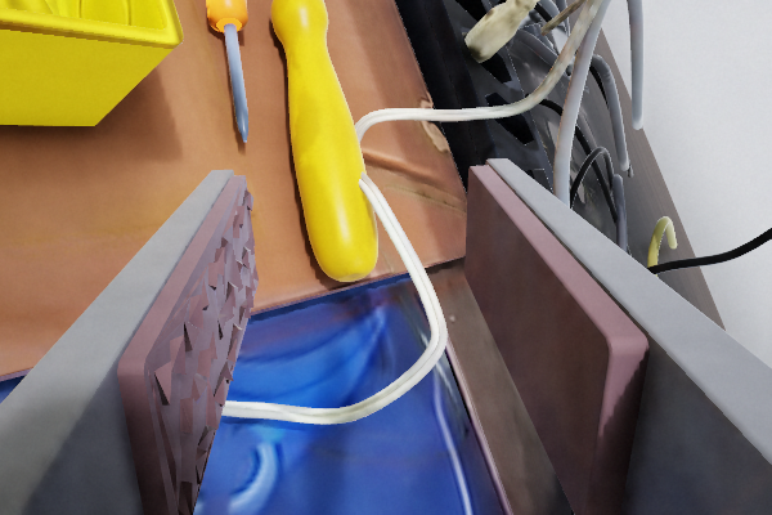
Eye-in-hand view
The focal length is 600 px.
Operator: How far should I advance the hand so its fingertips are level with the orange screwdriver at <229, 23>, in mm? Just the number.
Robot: 116
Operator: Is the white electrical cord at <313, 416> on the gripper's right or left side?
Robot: left
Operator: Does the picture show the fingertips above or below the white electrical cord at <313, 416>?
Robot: above
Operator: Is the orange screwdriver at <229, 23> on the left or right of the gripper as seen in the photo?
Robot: left
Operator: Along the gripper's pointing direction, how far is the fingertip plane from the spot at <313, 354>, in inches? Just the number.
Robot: 3.1
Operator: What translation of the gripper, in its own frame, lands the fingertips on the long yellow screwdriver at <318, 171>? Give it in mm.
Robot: left: 10, down: 14, forward: 87
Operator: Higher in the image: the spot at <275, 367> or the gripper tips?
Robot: the gripper tips
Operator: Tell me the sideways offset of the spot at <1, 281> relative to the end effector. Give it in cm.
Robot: left: 7.8
